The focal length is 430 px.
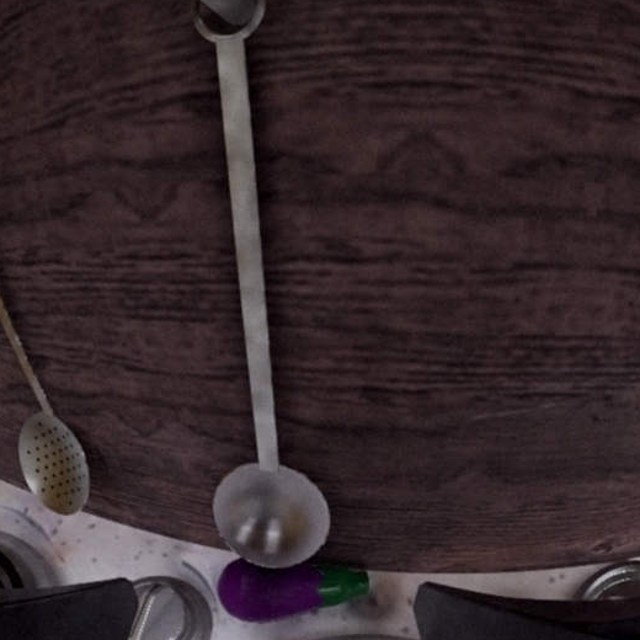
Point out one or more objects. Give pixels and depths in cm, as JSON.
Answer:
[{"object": "purple eggplant", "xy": [270, 593], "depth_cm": 15.8}, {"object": "silver slotted skimmer", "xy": [46, 472], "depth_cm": 18.5}, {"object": "silver ladle", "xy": [262, 522], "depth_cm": 16.3}]

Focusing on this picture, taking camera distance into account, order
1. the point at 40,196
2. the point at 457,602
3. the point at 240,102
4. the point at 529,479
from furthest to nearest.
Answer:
the point at 529,479 > the point at 40,196 > the point at 240,102 > the point at 457,602

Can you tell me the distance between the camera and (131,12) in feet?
0.306

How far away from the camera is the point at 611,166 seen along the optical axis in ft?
0.310

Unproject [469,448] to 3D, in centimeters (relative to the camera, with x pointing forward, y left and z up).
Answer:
(14.5, -5.4, -4.6)

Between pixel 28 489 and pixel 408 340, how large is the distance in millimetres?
261

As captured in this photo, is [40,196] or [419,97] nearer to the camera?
[419,97]

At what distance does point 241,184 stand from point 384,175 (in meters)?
0.037

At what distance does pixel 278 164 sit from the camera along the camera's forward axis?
0.361ft

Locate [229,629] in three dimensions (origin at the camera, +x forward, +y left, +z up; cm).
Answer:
(16.3, 3.9, -14.5)

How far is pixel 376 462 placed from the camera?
155 mm

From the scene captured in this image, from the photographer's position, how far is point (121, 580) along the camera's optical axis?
3.43 inches

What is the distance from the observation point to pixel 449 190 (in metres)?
0.106

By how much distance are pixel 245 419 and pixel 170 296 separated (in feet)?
0.174

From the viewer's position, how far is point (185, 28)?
0.095 metres

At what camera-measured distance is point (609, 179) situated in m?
0.096

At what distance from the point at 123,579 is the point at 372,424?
0.093 meters

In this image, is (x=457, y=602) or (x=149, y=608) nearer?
(x=457, y=602)
